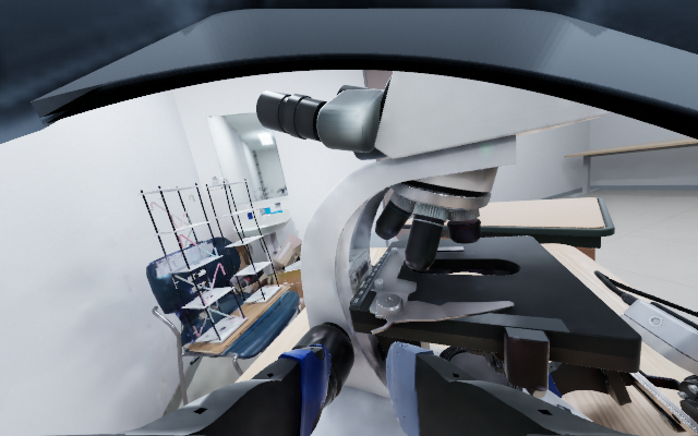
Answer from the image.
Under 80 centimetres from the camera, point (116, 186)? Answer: no
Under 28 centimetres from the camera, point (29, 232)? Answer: no
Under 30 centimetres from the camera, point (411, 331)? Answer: yes
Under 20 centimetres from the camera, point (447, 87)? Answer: yes
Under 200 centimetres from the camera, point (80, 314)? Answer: yes
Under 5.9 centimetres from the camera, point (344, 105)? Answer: no
